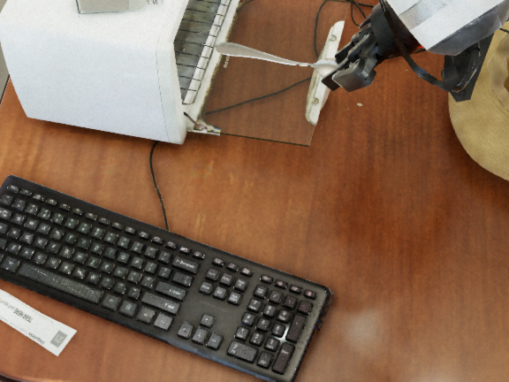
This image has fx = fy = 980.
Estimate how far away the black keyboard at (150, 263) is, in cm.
126.9
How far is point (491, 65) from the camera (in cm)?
127.9
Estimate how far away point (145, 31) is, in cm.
118.6
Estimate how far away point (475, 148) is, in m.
1.278
